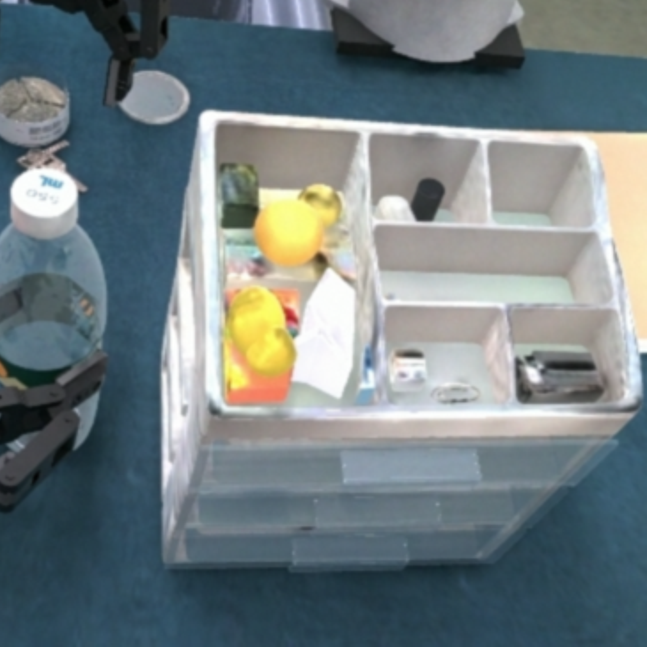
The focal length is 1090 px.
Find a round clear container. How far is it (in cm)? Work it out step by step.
Pixel: (27, 66)
Edges: (30, 60), (30, 146)
Apparent size = 146 - 60 = 86 px
Real size ≈ 7.0 cm
Depth = focal length × real size / apparent size = 1090 × 7.0 / 86 = 88.7 cm
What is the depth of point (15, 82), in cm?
85.1
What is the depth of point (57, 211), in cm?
51.8
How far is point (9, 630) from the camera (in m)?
0.619
